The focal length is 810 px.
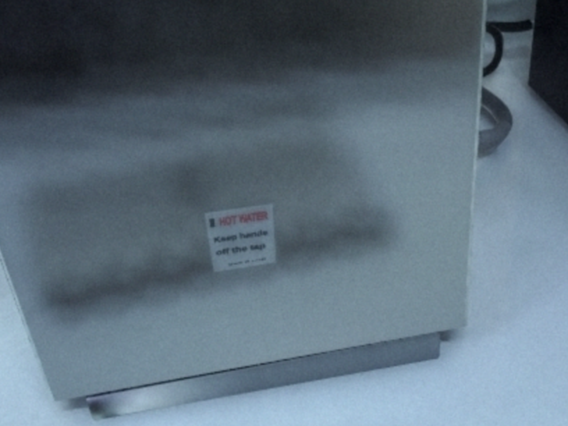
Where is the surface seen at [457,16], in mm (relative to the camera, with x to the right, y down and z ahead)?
(57, -65, 267)

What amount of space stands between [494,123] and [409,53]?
277 mm

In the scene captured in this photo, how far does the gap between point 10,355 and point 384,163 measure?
20.8 cm

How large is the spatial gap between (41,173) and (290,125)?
0.283 feet

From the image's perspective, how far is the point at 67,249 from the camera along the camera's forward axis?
29.3cm

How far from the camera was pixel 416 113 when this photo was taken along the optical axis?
285 mm

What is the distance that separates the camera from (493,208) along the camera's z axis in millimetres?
453

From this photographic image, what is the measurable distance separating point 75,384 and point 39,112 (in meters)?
0.12

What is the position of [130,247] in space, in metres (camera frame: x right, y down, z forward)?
(-0.056, 0.013, 0.297)

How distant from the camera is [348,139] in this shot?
0.29 meters

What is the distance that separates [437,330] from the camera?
1.136ft

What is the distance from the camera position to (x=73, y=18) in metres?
0.25

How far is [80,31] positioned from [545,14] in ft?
1.19

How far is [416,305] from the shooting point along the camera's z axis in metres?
0.34

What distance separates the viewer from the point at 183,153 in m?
0.28

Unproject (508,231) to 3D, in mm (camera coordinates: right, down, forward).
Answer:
(121, 10, 433)

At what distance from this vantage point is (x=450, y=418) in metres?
0.33
